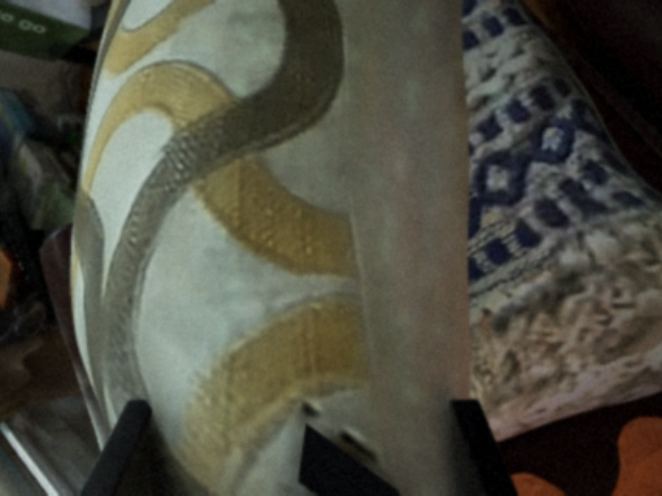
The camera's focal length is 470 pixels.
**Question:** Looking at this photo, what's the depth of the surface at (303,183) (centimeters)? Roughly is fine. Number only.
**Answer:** 13

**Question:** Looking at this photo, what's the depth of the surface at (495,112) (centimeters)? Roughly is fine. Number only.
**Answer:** 32

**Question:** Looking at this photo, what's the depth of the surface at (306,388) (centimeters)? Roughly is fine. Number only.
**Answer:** 10

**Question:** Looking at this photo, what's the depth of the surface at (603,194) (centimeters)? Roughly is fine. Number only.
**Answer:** 29

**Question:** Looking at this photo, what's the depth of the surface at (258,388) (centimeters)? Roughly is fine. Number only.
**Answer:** 10

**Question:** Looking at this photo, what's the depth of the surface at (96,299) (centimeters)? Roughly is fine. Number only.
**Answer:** 14

